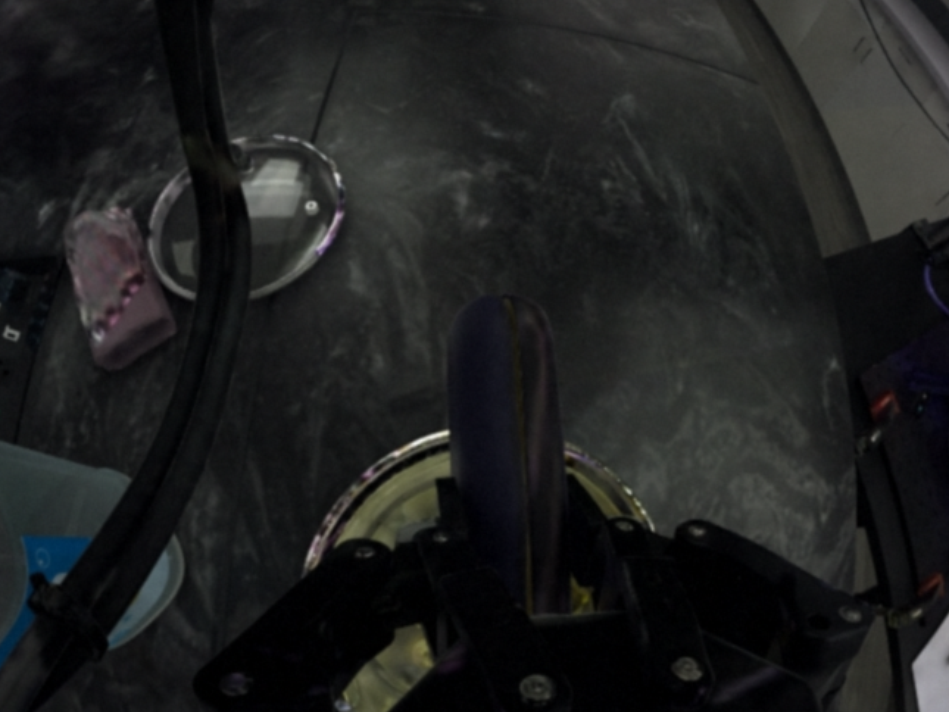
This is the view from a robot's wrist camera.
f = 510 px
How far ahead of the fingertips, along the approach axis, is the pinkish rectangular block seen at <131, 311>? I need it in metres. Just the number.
0.182
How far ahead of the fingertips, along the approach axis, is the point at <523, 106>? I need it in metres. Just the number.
0.316
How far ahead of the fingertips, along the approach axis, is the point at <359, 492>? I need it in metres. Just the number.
0.063
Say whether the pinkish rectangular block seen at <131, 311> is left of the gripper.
yes
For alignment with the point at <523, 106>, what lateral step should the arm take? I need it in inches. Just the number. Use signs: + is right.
2.9
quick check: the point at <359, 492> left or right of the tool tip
left
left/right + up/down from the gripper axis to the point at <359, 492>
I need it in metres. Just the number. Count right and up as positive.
[-0.055, -0.024]
